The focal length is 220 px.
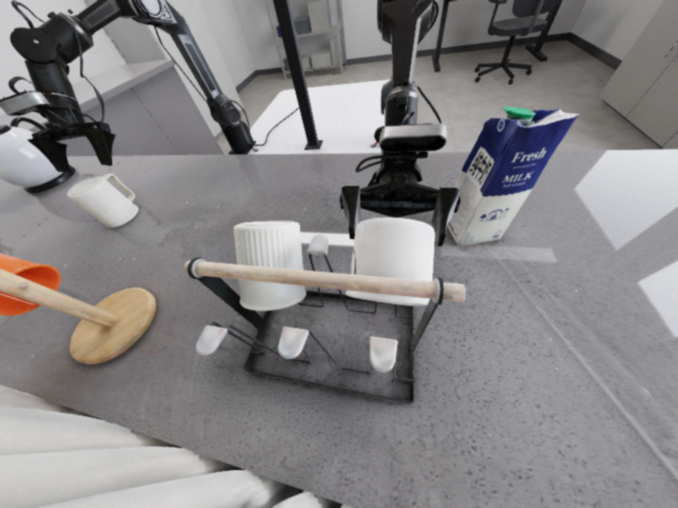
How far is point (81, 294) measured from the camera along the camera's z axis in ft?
1.464

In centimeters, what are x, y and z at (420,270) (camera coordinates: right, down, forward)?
(7.8, 1.6, 21.3)

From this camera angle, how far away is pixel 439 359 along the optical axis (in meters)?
0.296

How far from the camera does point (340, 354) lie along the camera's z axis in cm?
31.6

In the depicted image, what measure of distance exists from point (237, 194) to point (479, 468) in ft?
2.154

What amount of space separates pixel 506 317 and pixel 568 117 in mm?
247

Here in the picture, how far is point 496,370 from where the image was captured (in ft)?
0.919

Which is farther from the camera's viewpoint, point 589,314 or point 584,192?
point 584,192

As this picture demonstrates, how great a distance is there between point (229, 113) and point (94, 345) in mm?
739

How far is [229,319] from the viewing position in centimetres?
37.0

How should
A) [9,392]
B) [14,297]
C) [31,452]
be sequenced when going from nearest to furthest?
[31,452]
[9,392]
[14,297]

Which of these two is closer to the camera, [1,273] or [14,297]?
[1,273]

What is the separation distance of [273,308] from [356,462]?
19.2 centimetres

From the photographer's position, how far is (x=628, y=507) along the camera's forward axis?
0.672ft

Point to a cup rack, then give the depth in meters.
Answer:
(292, 340), 0.175 meters

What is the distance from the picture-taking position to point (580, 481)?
218mm

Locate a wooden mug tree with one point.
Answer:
(125,309)

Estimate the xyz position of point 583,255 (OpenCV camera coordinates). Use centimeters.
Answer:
(38.8, 0.2, 35.6)

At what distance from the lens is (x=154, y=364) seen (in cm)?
34.2

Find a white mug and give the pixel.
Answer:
[104, 205]
